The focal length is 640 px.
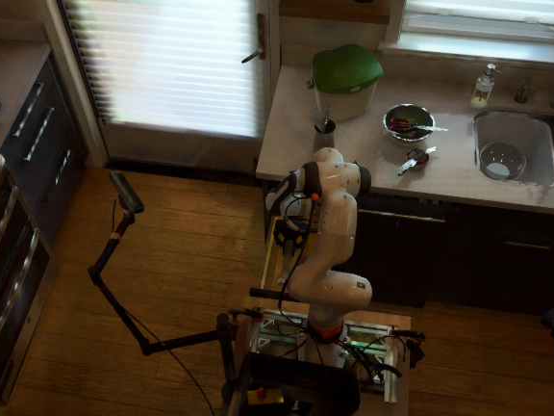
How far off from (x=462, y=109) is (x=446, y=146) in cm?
22.8

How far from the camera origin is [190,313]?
3154 millimetres

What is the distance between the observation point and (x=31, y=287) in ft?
9.665

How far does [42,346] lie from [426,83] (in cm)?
214.9

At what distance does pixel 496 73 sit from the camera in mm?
2713

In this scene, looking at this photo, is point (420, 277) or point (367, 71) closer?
point (367, 71)

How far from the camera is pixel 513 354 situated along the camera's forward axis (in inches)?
118.66

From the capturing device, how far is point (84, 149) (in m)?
3.578

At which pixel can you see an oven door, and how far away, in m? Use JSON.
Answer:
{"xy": [29, 286], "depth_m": 2.926}

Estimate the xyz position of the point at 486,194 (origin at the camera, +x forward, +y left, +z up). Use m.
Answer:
(2.422, -0.777, 0.052)

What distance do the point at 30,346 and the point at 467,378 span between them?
205.4 cm

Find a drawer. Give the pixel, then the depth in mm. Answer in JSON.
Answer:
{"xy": [56, 124], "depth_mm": 3198}

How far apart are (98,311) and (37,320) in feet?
0.937

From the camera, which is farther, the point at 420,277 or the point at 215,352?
the point at 215,352

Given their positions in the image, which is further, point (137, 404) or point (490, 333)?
point (490, 333)

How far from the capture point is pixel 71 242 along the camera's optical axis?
3.413 m

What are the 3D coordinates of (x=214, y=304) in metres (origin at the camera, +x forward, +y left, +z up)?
(3.181, 0.308, -0.479)

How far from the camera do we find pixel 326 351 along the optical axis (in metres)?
2.088

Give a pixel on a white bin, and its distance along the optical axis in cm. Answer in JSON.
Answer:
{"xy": [345, 80], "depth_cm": 247.6}

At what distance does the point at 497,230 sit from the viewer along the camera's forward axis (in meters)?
2.564
